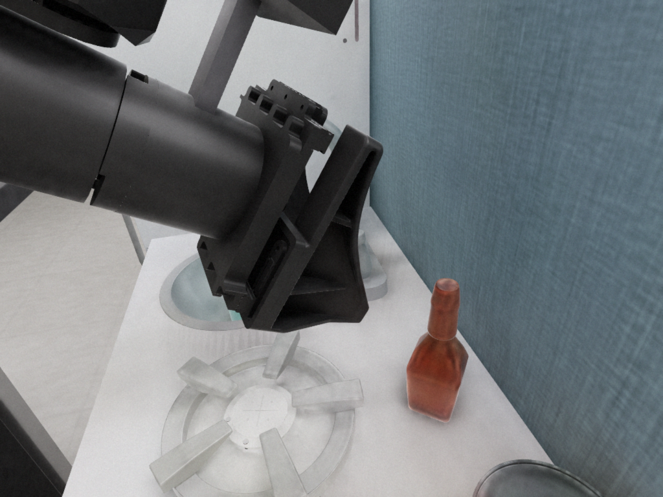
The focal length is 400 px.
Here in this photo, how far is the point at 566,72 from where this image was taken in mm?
184

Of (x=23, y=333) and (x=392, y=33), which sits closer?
(x=392, y=33)

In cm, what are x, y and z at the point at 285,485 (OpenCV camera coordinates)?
(-2.5, 12.9, 21.5)

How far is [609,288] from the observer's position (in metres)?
0.179

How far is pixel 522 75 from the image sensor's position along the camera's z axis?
213 mm

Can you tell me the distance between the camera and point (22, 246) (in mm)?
1527

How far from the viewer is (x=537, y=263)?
226 millimetres

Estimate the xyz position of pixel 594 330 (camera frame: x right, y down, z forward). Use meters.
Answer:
(0.127, 0.040, 0.192)

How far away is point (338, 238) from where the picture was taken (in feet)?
0.649

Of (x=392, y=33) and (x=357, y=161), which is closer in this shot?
(x=357, y=161)

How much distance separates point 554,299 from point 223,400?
227mm

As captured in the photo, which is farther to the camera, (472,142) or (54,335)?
(54,335)

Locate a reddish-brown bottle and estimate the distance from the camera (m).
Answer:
(445, 354), 0.243 m

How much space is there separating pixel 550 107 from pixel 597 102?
29mm

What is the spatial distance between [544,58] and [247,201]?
0.530ft

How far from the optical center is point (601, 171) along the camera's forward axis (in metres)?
0.174

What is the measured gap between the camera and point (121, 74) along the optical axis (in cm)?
14.1

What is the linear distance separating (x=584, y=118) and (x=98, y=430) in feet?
1.139
